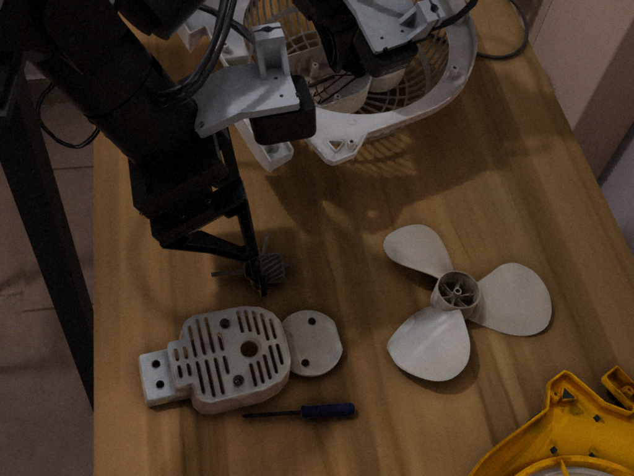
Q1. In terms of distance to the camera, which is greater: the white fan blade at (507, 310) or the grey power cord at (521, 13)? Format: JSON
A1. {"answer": "grey power cord"}

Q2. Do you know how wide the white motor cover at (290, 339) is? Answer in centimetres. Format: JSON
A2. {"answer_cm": 7.4}

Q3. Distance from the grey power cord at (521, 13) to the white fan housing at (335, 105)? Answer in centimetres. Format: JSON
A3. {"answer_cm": 29.7}

